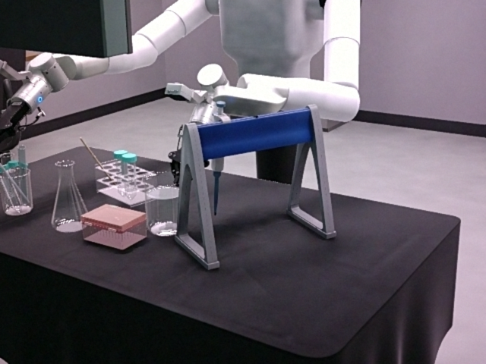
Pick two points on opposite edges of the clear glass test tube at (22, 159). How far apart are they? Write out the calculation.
Real size ≈ 7.4 cm
Edge pixels: (21, 144), (23, 175)
Apparent size = √((23 − 21)² + (175 − 144)²) = 31 px
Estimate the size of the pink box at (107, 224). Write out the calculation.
Real size ≈ 14.1 cm
Edge pixels: (80, 218), (146, 234)
Apparent size = √((146 − 80)² + (234 − 218)²) = 68 px
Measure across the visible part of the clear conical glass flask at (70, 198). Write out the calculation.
Real size ≈ 15.2 cm
Edge pixels: (68, 232), (73, 161)
Apparent size = √((73 − 68)² + (232 − 161)²) = 71 px
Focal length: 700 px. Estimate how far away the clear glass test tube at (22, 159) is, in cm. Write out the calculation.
Distance = focal length × real size ÷ apparent size = 700 × 7.4 ÷ 31 = 167.1 cm
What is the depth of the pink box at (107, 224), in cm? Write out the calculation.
Distance = focal length × real size ÷ apparent size = 700 × 14.1 ÷ 68 = 145.1 cm
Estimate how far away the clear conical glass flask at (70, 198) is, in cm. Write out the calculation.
Distance = focal length × real size ÷ apparent size = 700 × 15.2 ÷ 71 = 149.9 cm
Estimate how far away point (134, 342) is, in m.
1.27
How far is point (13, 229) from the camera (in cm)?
154.6
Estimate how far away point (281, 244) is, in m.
1.44
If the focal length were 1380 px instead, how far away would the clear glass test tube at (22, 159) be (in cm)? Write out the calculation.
Distance = focal length × real size ÷ apparent size = 1380 × 7.4 ÷ 31 = 329.4 cm
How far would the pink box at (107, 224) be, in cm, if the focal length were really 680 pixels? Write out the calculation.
Distance = focal length × real size ÷ apparent size = 680 × 14.1 ÷ 68 = 141.0 cm
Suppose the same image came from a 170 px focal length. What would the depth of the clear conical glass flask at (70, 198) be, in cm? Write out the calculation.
Distance = focal length × real size ÷ apparent size = 170 × 15.2 ÷ 71 = 36.4 cm
